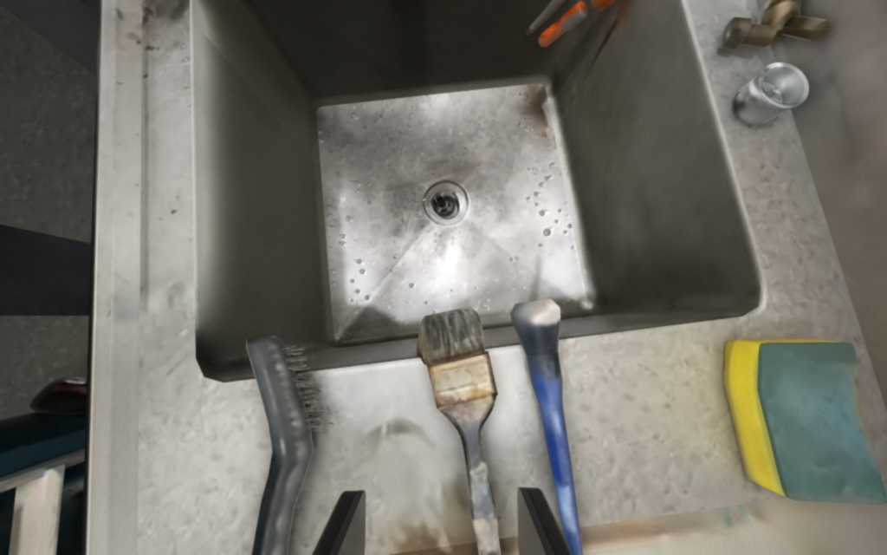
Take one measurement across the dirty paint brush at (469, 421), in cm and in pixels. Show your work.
Actual size ≈ 17.2 cm
Opposite edges: (442, 312), (498, 538)
Size in pixels = √((498 − 442)² + (538 − 312)²) = 233 px
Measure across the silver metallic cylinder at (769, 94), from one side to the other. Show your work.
Actual size ≈ 4.1 cm
Opposite edges: (759, 73), (780, 114)
Size in pixels = √((780 − 759)² + (114 − 73)²) = 46 px
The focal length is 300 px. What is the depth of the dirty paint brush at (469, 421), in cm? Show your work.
Distance from the camera = focal length × actual size ÷ size in pixels = 300 × 17.2 ÷ 233 = 22.1 cm
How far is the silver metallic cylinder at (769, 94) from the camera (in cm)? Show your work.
Distance from the camera = focal length × actual size ÷ size in pixels = 300 × 4.1 ÷ 46 = 26.7 cm
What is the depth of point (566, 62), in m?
0.525
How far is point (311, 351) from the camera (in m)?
0.438
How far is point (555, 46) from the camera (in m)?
0.527
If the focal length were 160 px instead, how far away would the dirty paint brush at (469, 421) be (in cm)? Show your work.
Distance from the camera = focal length × actual size ÷ size in pixels = 160 × 17.2 ÷ 233 = 11.8 cm
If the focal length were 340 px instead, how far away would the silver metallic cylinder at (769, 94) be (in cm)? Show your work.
Distance from the camera = focal length × actual size ÷ size in pixels = 340 × 4.1 ÷ 46 = 30.3 cm
